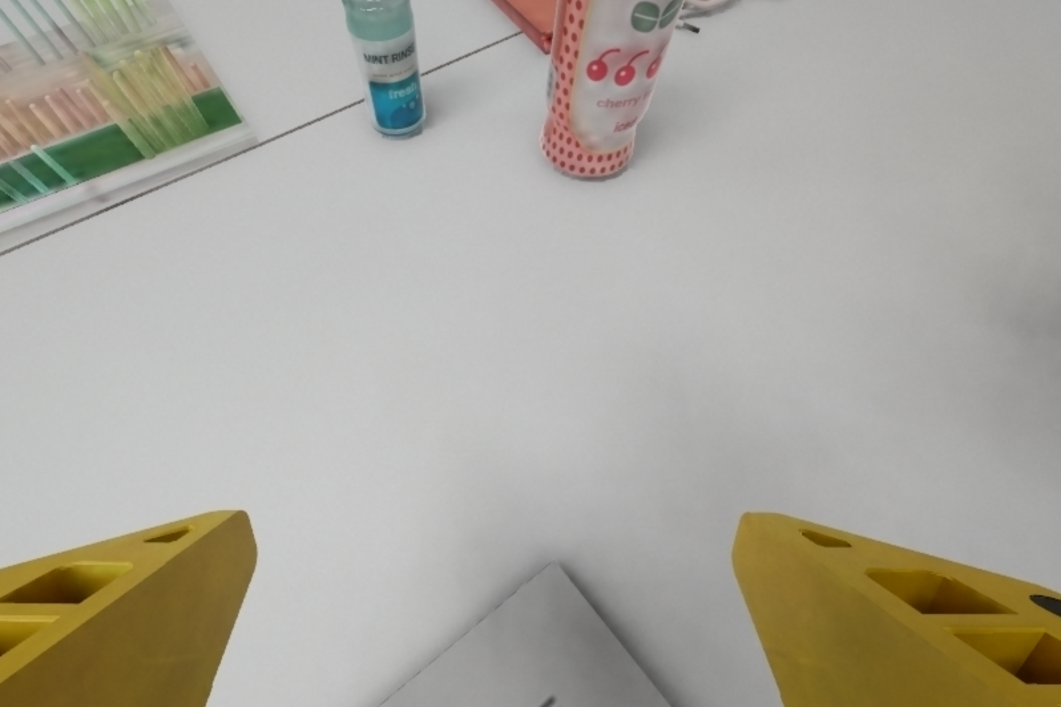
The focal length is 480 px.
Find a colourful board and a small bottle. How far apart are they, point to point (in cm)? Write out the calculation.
Colourful board: at (92, 126), depth ≈ 33.8 cm
Small bottle: at (395, 96), depth ≈ 31.3 cm
Difference in the image plane ≈ 21.9 cm
Depth difference = 33.8 − 31.3 = 2.5 cm
Total distance = √(difference in the image plane² + depth difference²) = √(21.9² + 2.5²) = 22.0 cm
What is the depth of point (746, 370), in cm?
25.6
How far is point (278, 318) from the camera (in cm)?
27.2
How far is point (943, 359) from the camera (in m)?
0.258
